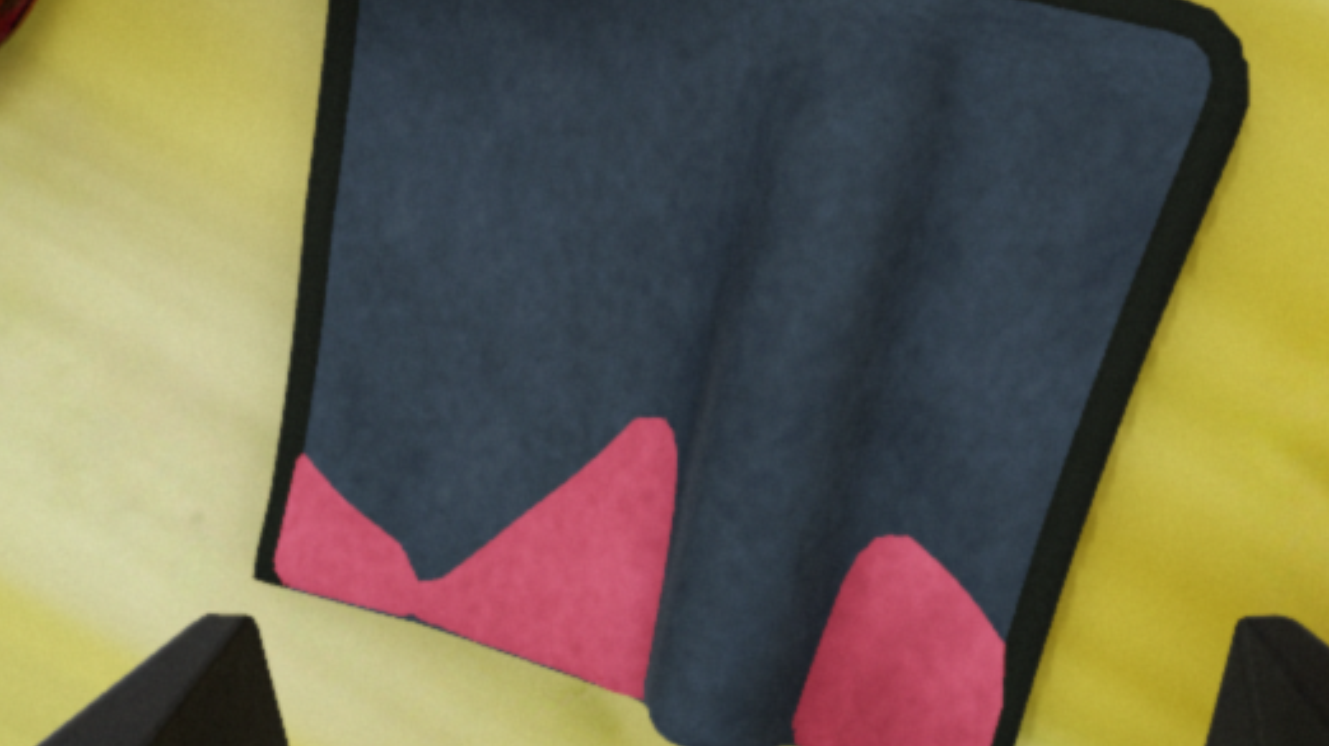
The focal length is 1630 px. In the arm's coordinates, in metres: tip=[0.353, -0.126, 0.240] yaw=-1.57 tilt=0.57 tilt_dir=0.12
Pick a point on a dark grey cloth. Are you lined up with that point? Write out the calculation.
Dark grey cloth: at (922, 268)
Spot straight below the gripper: (822, 447)
Gap right in the image ≈ 0.016 m
Gap up in the image ≈ 0.029 m
Image right, in the arm's axes = (cos(yaw), sin(yaw)) = (cos(-1.57), sin(-1.57)) = (0.001, -1.000)
Image up, in the arm's axes = (-sin(yaw), cos(yaw)) = (1.000, 0.001)
Move = gap right × image right + gap up × image up = 0.016 × (0.001, -1.000) + 0.029 × (1.000, 0.001) = (0.029, -0.016) m
Target = tip + move = (0.353, -0.126) + (0.029, -0.016) = (0.382, -0.142) m
Length of the move = √(0.029² + (-0.016)²) = 0.033 m
Lined up (within 0.02 m)? 0.033 ≥ 0.02, so no
